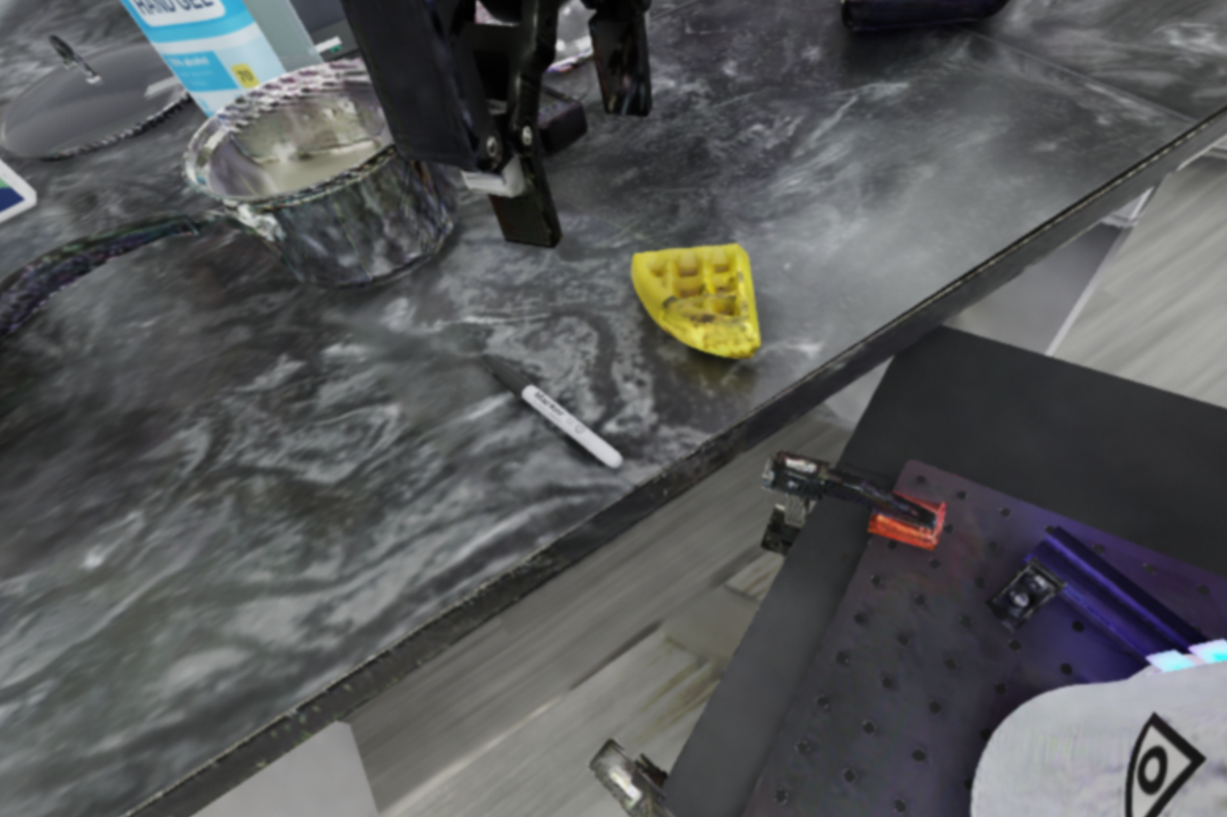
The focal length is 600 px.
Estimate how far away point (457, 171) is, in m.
0.56
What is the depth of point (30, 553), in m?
0.38
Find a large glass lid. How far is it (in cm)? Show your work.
Pixel: (67, 105)
Edge pixels: (17, 95), (183, 108)
Span in the image = √((183 - 17)² + (108 - 95)²) = 167 px
Physical span ≈ 19.9 cm
Depth = focal length · physical span / span in the image = 600 · 19.9 / 167 = 71.5 cm
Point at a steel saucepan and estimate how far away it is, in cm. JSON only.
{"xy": [274, 187], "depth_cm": 49.7}
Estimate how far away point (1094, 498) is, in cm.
37.2
